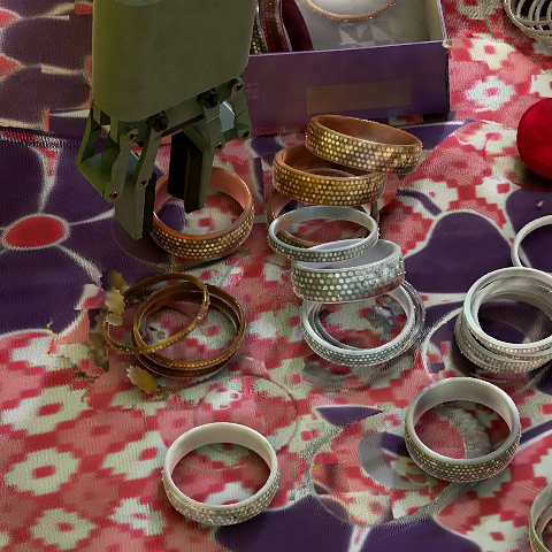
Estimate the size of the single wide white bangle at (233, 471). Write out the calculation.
True size ≈ 6.4 cm
Endpoints: (164, 485), (278, 462)
Size in pixels = √((278 − 164)² + (485 − 462)²) = 116 px
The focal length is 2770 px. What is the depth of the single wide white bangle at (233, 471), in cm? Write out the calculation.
Distance = focal length × true size ÷ size in pixels = 2770 × 6.4 ÷ 116 = 152.8 cm
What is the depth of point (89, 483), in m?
1.547
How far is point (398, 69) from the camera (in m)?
1.716
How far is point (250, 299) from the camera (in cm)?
164.4
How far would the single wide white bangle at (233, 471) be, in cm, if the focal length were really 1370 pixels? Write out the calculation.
Distance = focal length × true size ÷ size in pixels = 1370 × 6.4 ÷ 116 = 75.6 cm
